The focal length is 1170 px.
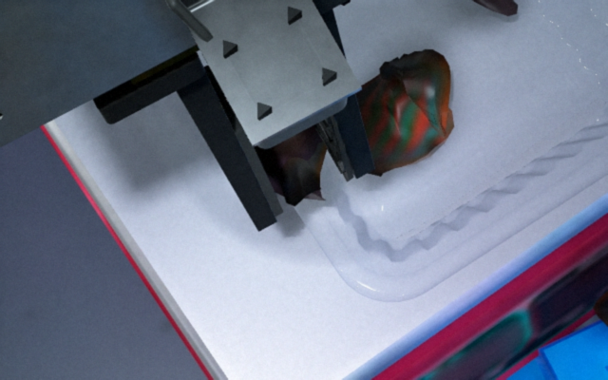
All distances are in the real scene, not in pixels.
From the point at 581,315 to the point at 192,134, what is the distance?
0.170 meters

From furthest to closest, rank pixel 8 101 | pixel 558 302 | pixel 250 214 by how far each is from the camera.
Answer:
pixel 558 302 > pixel 250 214 > pixel 8 101

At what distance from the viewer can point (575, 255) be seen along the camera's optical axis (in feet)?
1.402

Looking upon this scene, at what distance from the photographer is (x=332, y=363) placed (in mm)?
384

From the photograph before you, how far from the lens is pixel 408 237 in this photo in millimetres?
395

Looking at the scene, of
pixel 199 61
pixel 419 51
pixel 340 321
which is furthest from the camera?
pixel 419 51

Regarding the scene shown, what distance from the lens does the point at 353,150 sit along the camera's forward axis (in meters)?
0.342

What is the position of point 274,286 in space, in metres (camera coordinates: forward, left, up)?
(0.392, 0.010, -0.032)

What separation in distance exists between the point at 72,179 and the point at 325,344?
0.596 feet

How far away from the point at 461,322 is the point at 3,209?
0.217m

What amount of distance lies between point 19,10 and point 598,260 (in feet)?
0.876

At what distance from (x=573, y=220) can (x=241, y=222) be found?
112 millimetres

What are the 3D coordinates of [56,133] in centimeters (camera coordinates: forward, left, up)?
(41.2, 8.7, 2.0)

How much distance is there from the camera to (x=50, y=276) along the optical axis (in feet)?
1.662

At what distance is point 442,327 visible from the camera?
0.395m

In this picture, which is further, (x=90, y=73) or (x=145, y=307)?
(x=145, y=307)

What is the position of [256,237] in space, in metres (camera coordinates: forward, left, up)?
(0.397, 0.016, -0.016)

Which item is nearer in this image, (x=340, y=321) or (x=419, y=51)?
(x=340, y=321)

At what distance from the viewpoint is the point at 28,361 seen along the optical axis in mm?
496

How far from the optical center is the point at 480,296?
1.284 ft

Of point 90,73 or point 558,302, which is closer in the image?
point 90,73

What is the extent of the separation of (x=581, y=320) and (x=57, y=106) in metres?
0.265

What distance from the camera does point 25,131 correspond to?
268mm
